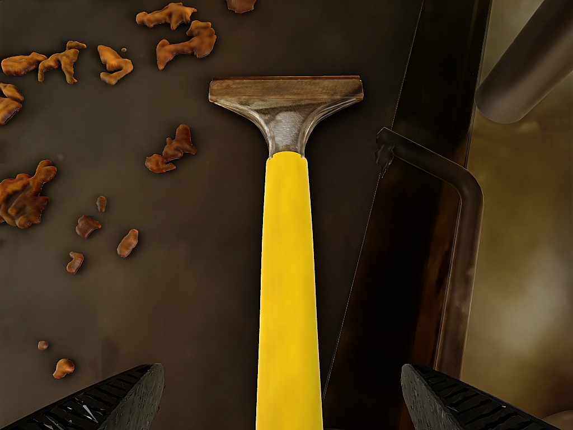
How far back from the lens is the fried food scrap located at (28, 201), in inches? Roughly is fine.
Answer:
approx. 8 in
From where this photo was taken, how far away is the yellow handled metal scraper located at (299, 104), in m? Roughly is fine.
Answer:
approx. 0.22 m
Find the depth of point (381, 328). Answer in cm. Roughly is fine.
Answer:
approx. 25 cm
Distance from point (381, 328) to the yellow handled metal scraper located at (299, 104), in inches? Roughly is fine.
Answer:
approx. 6 in
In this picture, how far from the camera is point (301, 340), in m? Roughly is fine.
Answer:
approx. 0.16 m
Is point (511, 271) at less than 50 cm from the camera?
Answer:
yes
